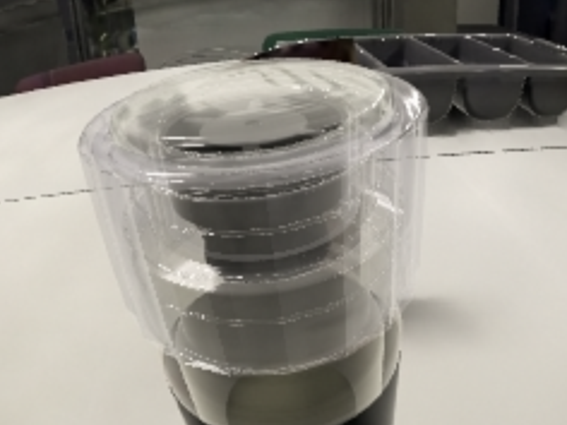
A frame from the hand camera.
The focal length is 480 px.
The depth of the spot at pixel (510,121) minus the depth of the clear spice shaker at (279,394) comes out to 651 mm.
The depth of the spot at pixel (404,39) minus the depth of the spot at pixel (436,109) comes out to 188 mm.
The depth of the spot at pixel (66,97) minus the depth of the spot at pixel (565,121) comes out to 417 mm.
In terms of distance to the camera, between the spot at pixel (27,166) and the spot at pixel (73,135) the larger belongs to the spot at pixel (73,135).
